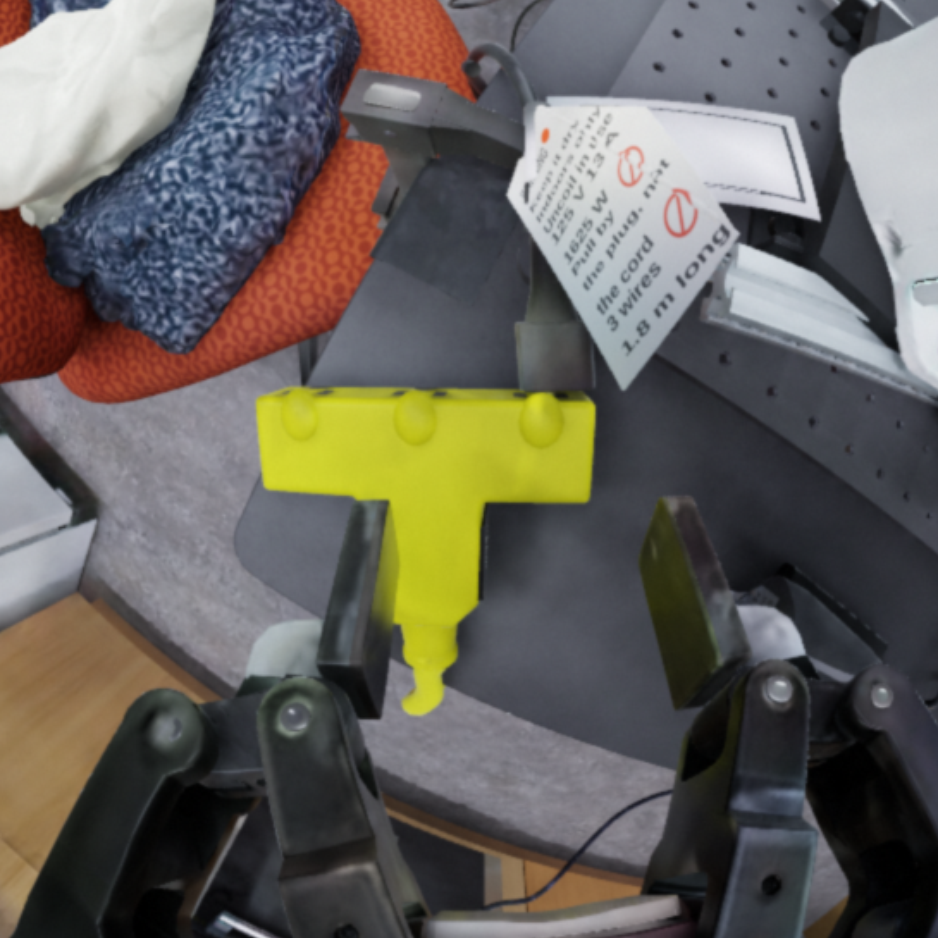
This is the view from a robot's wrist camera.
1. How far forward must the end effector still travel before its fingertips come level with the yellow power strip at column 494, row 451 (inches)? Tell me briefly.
About 1.8 inches along the axis.
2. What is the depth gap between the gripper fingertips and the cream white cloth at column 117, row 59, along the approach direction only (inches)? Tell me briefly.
Looks like 11.0 inches.
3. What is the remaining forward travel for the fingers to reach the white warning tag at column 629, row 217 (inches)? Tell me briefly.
1.7 inches in the pointing direction.
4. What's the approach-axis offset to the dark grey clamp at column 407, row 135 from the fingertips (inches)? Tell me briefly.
4.1 inches from the fingertips.
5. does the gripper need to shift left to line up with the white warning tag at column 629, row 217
No
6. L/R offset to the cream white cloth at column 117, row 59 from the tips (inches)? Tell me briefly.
It's 10.9 inches to the left.
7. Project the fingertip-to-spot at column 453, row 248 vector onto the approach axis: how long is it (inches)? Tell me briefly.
Around 4.6 inches to go.
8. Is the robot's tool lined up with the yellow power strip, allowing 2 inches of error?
Yes
